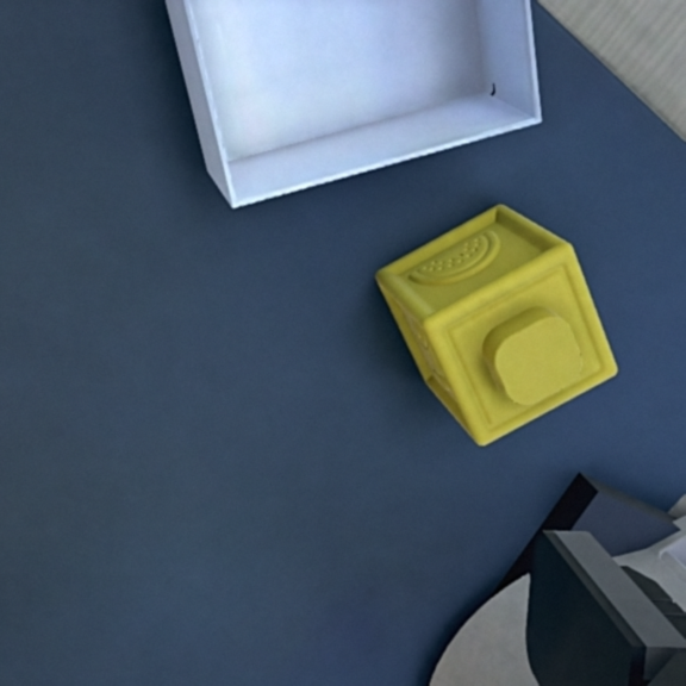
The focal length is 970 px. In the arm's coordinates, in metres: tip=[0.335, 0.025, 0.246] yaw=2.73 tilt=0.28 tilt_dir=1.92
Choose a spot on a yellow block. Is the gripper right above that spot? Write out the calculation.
Yellow block: at (513, 354)
Where the gripper would land: (142, 234)
Gap right in the picture ≈ 0.108 m
Gap up in the picture ≈ -0.024 m
Picture right, in the arm's axes = (cos(yaw), sin(yaw)) = (cos(2.73), sin(2.73)) = (-0.916, 0.400)
Picture up, in the arm's axes = (-sin(yaw), cos(yaw)) = (-0.400, -0.916)
Move = gap right × picture right + gap up × picture up = 0.108 × (-0.916, 0.400) + (-0.024) × (-0.400, -0.916) = (-0.089, 0.065) m
Target = tip + move = (0.335, 0.025) + (-0.089, 0.065) = (0.246, 0.090) m
Distance to move = √((-0.089)² + 0.065²) = 0.110 m
Lined up (within 0.02 m)? 0.110 ≥ 0.02, so no
